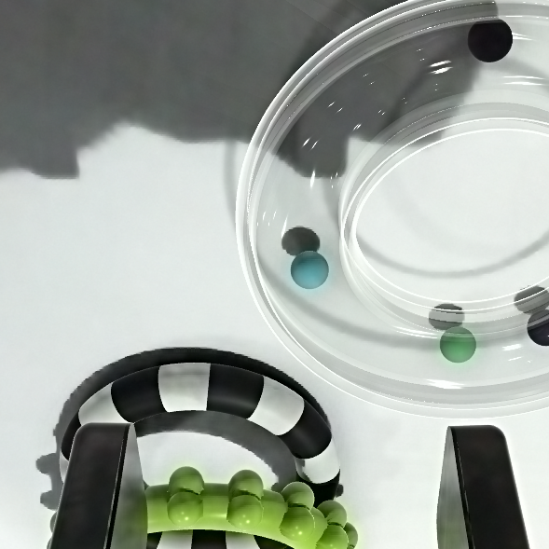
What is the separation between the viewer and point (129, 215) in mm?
191

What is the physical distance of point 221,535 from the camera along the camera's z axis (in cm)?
23.8

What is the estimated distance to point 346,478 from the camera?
0.236m

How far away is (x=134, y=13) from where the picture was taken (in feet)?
0.545

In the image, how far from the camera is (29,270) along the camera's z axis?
200mm

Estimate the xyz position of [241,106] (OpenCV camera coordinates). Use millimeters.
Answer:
(-6, -29, 177)

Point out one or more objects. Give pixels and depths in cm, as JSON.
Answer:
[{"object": "green ring", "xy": [293, 523], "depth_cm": 20.7}, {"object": "clear ring", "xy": [413, 47], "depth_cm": 14.8}]

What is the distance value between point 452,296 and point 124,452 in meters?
0.095

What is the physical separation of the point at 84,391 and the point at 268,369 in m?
0.040

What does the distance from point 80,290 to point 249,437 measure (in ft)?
0.173

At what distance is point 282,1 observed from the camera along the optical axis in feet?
0.540

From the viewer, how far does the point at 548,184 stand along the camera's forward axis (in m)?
0.185

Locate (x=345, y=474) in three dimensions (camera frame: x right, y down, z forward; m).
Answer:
(0.016, 0.045, 0.235)

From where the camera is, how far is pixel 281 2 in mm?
165
